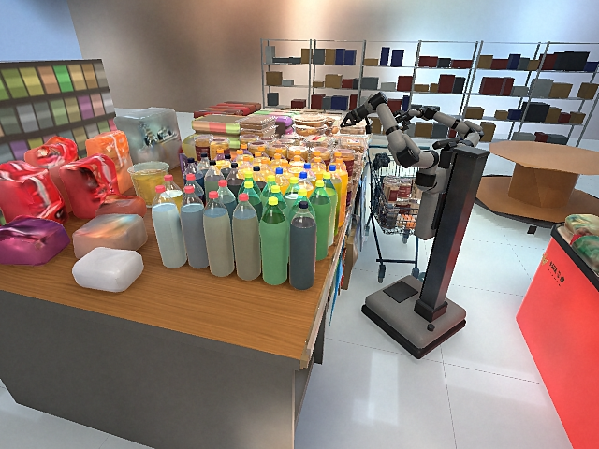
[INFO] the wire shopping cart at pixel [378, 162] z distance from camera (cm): 268.0
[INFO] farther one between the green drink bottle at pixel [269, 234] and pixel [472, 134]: pixel [472, 134]
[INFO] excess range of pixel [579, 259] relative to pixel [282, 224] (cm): 55.3
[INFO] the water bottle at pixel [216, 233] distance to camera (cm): 112.9
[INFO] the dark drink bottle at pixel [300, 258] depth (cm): 109.2
